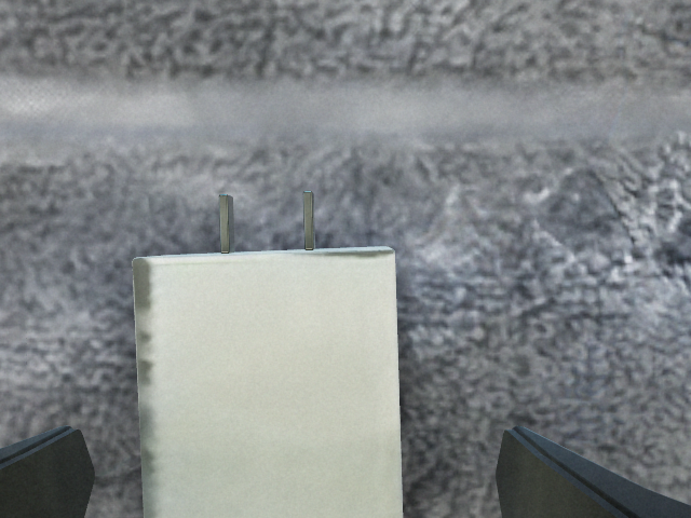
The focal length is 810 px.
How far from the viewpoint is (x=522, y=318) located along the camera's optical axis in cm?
13.5

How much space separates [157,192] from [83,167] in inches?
0.53

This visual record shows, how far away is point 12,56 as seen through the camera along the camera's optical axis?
0.137 meters

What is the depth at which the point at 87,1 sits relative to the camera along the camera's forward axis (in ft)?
0.446

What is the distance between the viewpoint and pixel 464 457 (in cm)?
14.1

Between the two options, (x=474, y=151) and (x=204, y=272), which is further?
(x=474, y=151)

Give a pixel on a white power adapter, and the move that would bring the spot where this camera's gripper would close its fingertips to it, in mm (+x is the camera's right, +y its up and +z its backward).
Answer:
(280, 399), offset (-2, 8, 5)

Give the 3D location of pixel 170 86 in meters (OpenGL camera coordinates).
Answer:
(-0.030, 0.030, -0.141)

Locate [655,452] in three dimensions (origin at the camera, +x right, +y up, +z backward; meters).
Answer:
(0.053, -0.033, -0.139)

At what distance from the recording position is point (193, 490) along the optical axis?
114 millimetres

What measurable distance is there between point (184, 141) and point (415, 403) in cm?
6.0

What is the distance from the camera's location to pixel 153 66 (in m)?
0.139

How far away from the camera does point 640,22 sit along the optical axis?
0.464 ft

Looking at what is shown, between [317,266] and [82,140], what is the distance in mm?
54

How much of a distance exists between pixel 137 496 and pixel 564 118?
100 mm

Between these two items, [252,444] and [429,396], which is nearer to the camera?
[252,444]

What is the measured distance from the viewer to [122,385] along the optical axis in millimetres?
138
